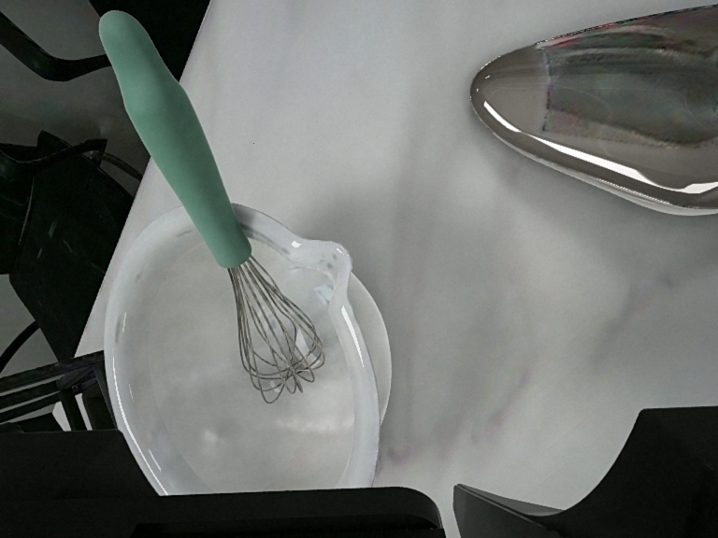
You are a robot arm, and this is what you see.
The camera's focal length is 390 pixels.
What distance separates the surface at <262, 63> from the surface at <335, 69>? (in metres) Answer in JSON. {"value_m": 0.081}
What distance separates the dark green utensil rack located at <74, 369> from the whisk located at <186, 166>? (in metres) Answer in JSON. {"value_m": 0.292}
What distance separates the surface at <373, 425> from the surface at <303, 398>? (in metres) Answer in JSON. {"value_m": 0.175}
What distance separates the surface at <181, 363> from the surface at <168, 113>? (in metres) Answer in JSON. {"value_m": 0.225}
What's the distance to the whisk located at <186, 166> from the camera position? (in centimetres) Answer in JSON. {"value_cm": 16.7}
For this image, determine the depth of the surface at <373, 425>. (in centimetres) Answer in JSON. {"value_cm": 18.3}
